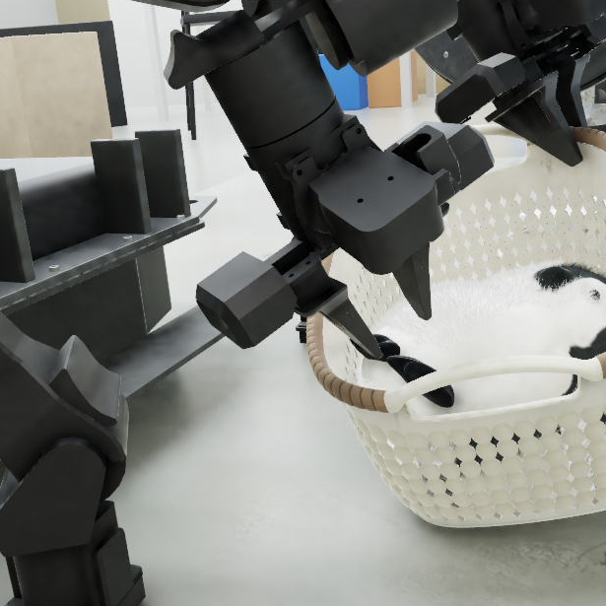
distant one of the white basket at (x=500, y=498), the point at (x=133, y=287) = point at (x=133, y=287)
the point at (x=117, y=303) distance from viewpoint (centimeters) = 84.9
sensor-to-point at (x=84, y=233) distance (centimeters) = 76.4
